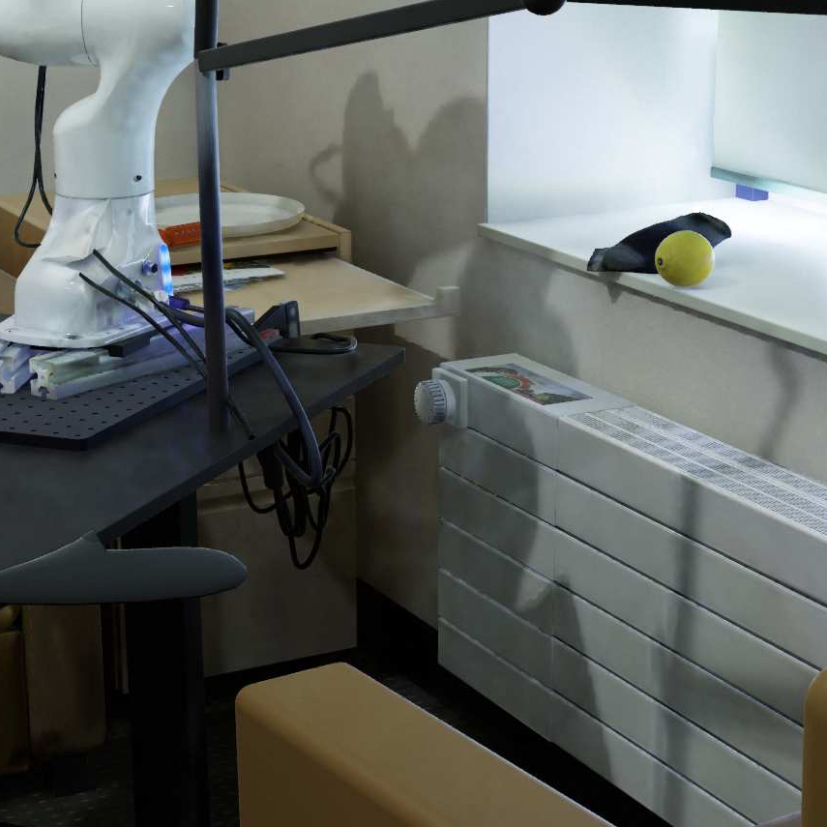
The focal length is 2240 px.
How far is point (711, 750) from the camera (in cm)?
254.6
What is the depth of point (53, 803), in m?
3.092
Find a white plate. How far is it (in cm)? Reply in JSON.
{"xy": [282, 213], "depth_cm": 338.9}
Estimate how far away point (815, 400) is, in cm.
249.3
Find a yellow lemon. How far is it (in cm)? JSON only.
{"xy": [682, 253], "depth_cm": 266.8}
